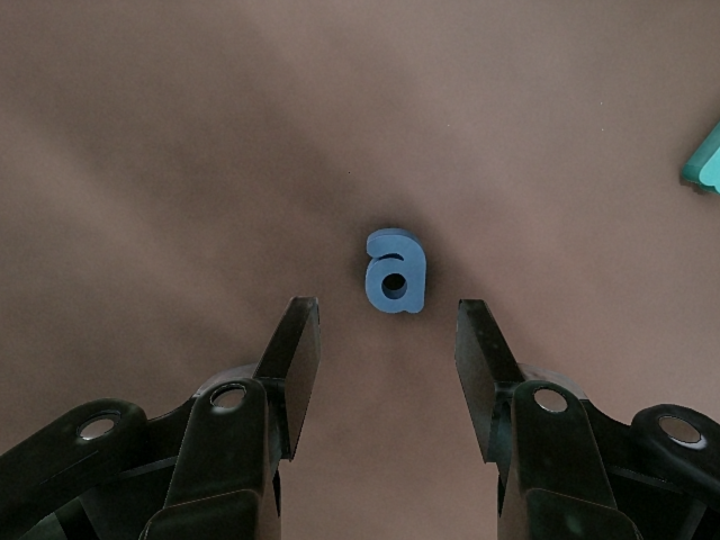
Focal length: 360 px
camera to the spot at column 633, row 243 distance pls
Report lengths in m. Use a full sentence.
The range from the camera to the spot at column 633, row 243 is 0.135 m.

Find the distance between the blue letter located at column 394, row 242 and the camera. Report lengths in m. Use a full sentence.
The blue letter located at column 394, row 242 sits 0.133 m from the camera.

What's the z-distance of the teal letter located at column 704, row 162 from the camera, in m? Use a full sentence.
The scene depth at the teal letter located at column 704, row 162 is 0.114 m.

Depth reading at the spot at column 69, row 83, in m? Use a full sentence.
The z-distance from the camera to the spot at column 69, row 83 is 0.127 m.

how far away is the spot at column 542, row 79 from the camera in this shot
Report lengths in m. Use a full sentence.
Looking through the camera, the spot at column 542, row 79 is about 0.115 m away.

